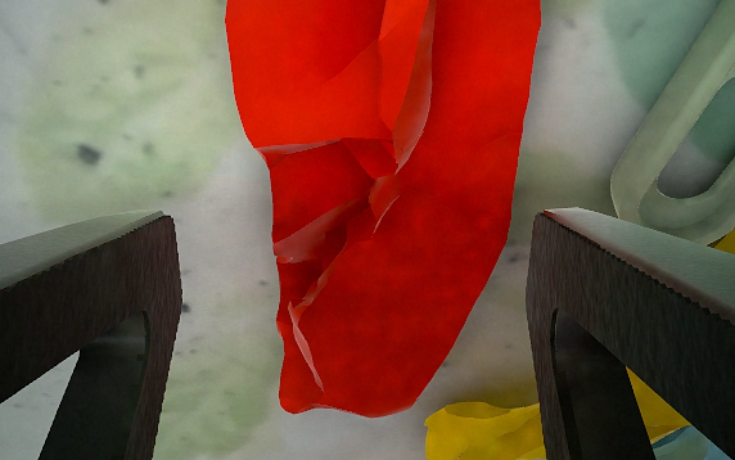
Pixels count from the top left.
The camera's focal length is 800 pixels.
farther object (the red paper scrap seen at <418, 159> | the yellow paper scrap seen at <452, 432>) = yellow paper scrap
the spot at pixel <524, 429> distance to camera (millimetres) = 152
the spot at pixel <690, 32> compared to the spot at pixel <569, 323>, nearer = spot at pixel <569, 323>
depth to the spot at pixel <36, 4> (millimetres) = 100
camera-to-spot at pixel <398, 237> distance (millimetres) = 111
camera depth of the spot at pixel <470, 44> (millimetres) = 93
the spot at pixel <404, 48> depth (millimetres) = 78
